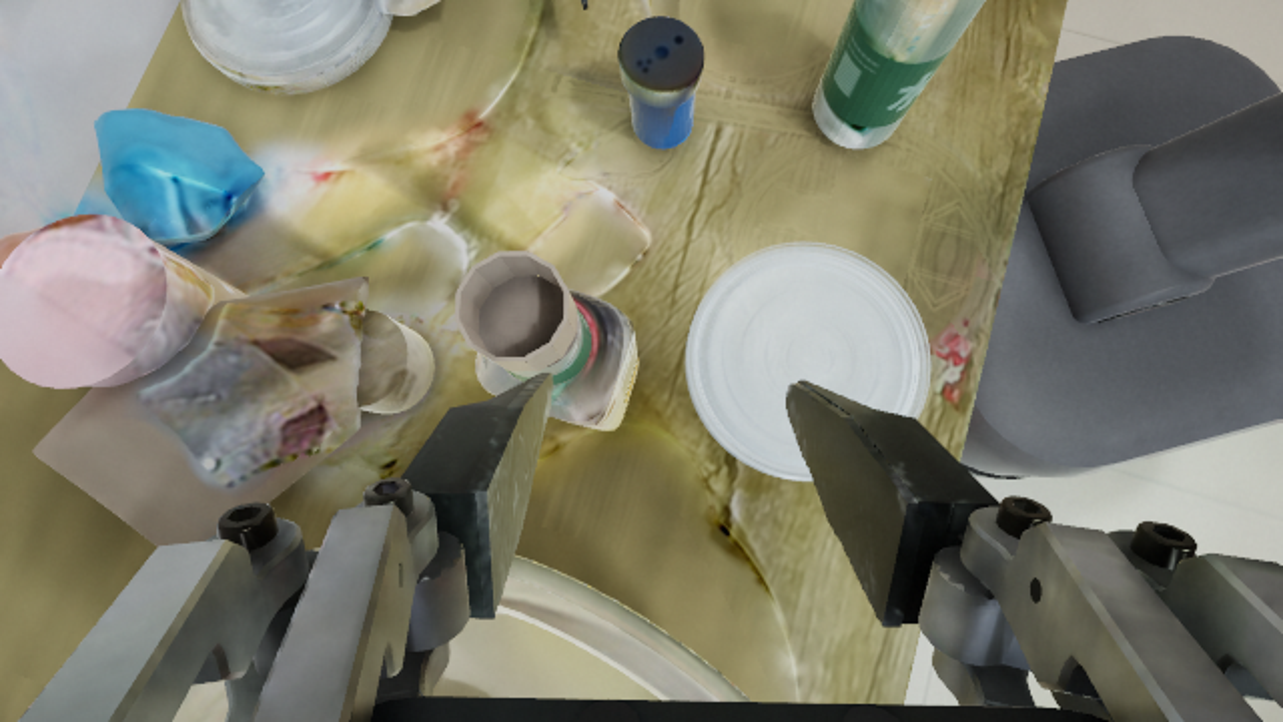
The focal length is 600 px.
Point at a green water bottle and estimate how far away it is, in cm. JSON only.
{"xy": [921, 39], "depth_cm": 29.1}
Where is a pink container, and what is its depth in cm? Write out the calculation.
Pixel: (73, 279)
Edge pixels: (59, 388), (150, 238)
Size in pixels = √((150 − 59)² + (388 − 238)²) = 175 px
Real size ≈ 8.0 cm
Distance from the camera = focal length × real size / size in pixels = 600 × 8.0 / 175 = 27.4 cm
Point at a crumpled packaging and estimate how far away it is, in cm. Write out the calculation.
Pixel: (233, 394)
Edge pixels: (186, 345), (285, 489)
Size in pixels = √((285 − 186)² + (489 − 345)²) = 175 px
Real size ≈ 8.9 cm
Distance from the camera = focal length × real size / size in pixels = 600 × 8.9 / 175 = 30.5 cm
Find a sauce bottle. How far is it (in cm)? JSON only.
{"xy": [532, 309], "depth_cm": 20.0}
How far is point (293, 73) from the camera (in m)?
0.395
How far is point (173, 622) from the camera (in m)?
0.044
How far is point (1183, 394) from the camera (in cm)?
76.1
